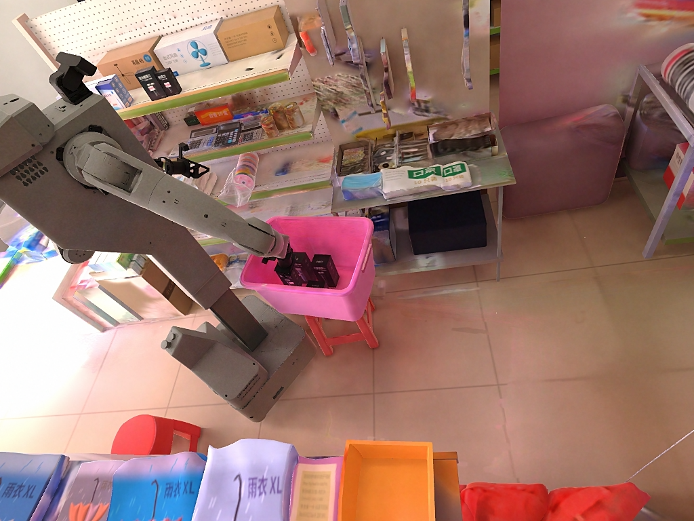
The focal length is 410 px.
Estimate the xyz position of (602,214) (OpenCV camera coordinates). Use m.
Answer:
(1.474, -0.264, 2.364)

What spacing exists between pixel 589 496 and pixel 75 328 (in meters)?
3.06

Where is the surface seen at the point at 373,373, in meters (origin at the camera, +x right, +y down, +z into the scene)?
(0.140, 0.588, 2.134)

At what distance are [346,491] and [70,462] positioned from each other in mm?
1020

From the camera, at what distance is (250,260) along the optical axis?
1.81 meters

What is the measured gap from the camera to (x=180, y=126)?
2.17m

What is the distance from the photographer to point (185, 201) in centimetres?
111.5

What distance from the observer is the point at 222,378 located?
1869 millimetres

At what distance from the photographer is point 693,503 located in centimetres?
150.0

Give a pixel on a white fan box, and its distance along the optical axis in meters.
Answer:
(204, 39), 1.725 meters

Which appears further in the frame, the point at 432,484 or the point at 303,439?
the point at 303,439

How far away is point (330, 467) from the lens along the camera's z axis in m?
1.13

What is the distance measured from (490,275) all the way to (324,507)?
5.289 ft

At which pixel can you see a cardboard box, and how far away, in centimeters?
(263,24), 166.6 centimeters

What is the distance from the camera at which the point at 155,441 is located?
1.86 metres

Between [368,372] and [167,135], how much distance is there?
163.0cm

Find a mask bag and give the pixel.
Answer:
[426, 178]

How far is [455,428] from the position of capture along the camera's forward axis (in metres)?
1.87

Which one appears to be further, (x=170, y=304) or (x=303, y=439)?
(x=170, y=304)

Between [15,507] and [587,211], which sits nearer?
[15,507]
